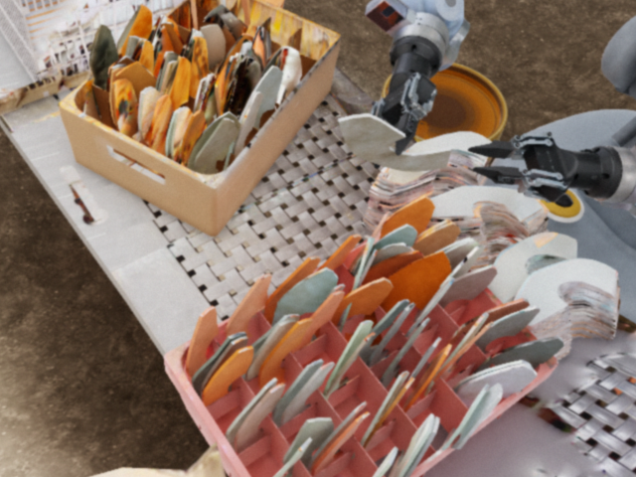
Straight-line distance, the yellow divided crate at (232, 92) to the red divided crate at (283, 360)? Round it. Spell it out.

forty-six centimetres

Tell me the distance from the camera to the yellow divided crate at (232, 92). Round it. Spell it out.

one hundred twenty-three centimetres

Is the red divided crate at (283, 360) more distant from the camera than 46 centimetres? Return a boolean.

true

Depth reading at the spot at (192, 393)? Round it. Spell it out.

ninety-three centimetres

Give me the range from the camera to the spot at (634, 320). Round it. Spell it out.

one hundred thirty-seven centimetres

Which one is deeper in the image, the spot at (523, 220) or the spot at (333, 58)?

the spot at (333, 58)

